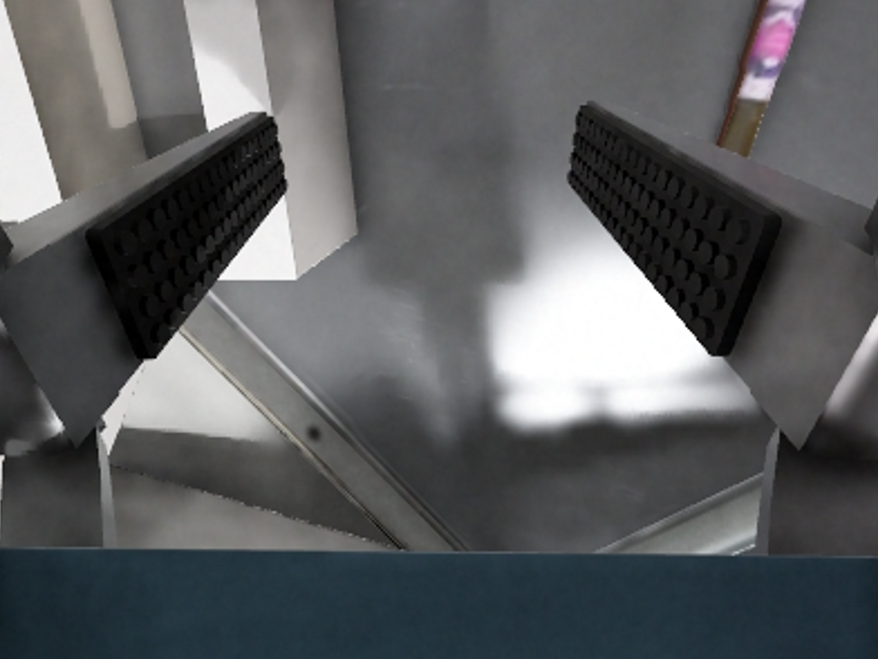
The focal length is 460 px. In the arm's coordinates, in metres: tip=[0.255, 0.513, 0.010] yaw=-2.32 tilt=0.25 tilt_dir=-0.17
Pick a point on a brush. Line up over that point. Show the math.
Brush: at (776, 12)
Where the gripper would land: (456, 135)
Error right in the picture ≈ 0.128 m
Error up in the picture ≈ 0.043 m
Picture right, in the arm's axes = (cos(yaw), sin(yaw)) = (cos(-2.32), sin(-2.32)) = (-0.681, -0.732)
Picture up, in the arm's axes = (-sin(yaw), cos(yaw)) = (0.732, -0.681)
Move = error right · picture right + error up · picture up = 0.128 · (-0.681, -0.732) + 0.043 · (0.732, -0.681) = (-0.056, -0.123) m
Target = tip + move = (0.255, 0.513) + (-0.056, -0.123) = (0.199, 0.390) m
Length of the move = √((-0.056)² + (-0.123)²) = 0.135 m
Lined up before moving (within 0.02 m)? 0.135 ≥ 0.02, so no
